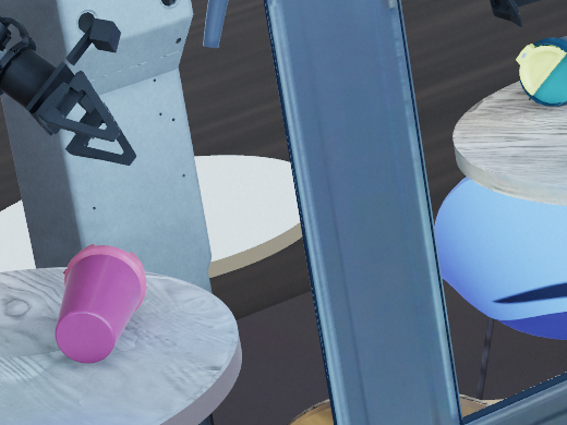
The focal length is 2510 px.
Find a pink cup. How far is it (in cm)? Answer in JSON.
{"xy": [98, 301], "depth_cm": 256.0}
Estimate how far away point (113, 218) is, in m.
3.181
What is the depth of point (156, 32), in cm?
310.2
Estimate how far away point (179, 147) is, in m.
3.217
